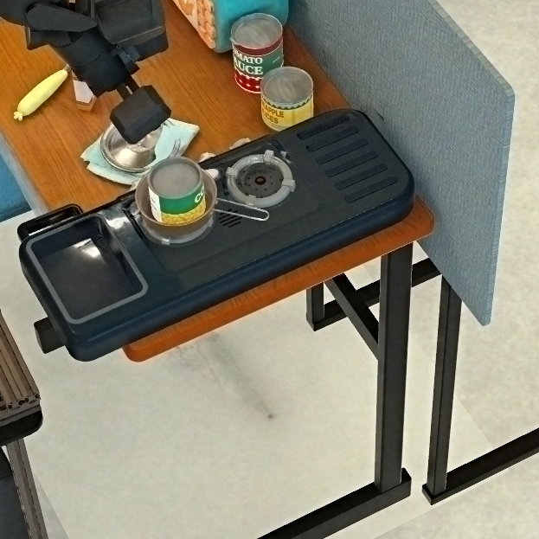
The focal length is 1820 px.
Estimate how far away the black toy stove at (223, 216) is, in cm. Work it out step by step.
Actual size ≈ 47.2 cm
Edges: (39, 300), (389, 142)
Apparent size = sqrt((389 - 39)^2 + (300 - 142)^2) = 384 px
Depth = focal length * actual size / apparent size = 1820 * 47.2 / 384 = 223.7 cm
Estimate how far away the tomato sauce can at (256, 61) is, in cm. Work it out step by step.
Actual size ≈ 10.4 cm
Edges: (255, 13), (257, 93)
Apparent size = sqrt((257 - 255)^2 + (93 - 13)^2) = 80 px
Depth = focal length * actual size / apparent size = 1820 * 10.4 / 80 = 236.6 cm
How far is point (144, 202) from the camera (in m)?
2.18
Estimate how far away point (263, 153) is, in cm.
224.9
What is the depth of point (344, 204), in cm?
219.4
